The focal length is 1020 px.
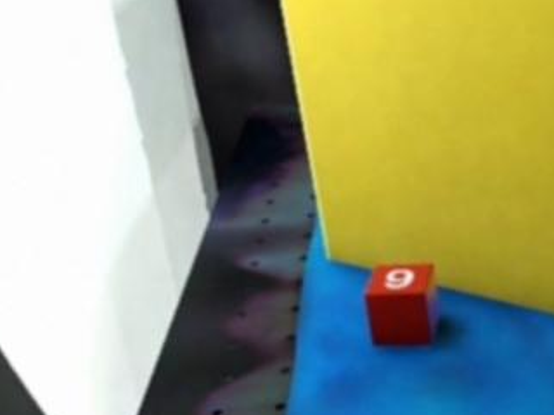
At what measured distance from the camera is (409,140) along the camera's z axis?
0.510m

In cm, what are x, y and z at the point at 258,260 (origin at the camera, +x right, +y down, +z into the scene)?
(-1.1, 3.2, 61.4)

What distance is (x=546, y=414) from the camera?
42.3 centimetres

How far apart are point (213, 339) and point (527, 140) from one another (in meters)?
0.194

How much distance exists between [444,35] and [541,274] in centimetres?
12.4

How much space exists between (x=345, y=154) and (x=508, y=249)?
0.342 ft

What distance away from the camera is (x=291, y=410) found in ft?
1.511

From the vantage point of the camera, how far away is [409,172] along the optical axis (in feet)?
1.702

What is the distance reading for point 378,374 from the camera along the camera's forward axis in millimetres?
474

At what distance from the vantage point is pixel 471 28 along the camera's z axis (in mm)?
457

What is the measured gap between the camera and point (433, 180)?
510mm

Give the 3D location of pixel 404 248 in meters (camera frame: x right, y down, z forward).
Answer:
(0.068, 0.022, 0.544)

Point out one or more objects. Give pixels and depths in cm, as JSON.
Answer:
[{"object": "red cube", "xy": [392, 301], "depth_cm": 48.2}]

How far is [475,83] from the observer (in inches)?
18.42

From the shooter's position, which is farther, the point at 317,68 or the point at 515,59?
the point at 317,68

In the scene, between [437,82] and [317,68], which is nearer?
[437,82]

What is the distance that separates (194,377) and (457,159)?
0.169 meters

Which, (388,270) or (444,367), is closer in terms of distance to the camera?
(444,367)
